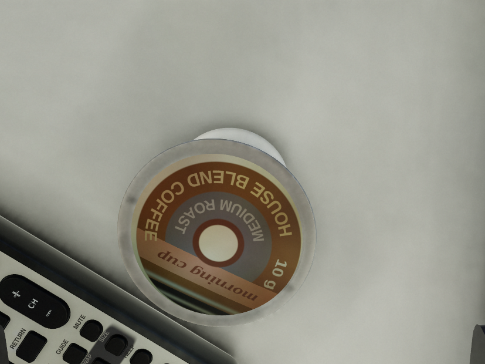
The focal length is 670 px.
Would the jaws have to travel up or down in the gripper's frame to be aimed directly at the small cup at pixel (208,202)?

up

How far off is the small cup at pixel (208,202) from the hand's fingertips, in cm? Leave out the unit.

4.4

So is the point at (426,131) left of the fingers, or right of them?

right

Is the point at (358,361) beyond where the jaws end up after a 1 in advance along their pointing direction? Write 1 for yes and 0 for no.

1

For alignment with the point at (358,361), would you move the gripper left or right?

right

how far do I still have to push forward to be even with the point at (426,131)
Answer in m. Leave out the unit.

0.088

